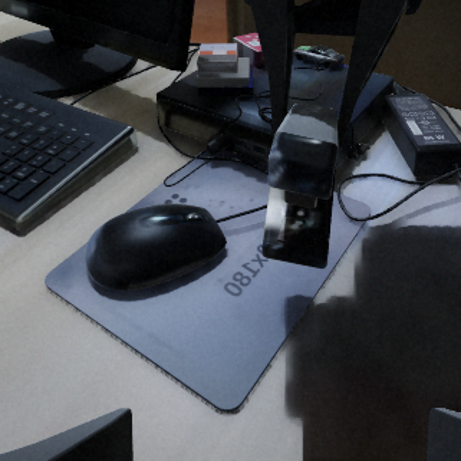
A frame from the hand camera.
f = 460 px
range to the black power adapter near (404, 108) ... 0.466 meters.
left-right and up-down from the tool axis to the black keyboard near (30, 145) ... Left by 0.210 meters, up by 0.069 meters.
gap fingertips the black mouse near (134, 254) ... 0.234 meters.
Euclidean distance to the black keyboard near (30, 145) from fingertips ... 0.422 meters.
